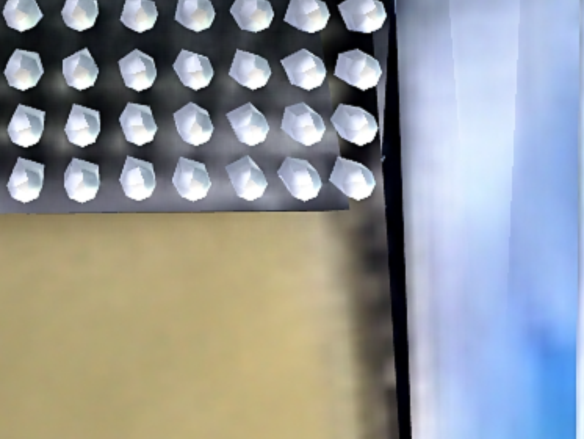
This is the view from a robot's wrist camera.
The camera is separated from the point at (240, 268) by 14.0 centimetres.
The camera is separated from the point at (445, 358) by 16.2 centimetres.
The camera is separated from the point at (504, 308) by 16.1 centimetres.
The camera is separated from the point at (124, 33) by 12.7 centimetres.
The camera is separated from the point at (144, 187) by 12.4 centimetres.
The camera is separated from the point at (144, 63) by 12.1 centimetres.
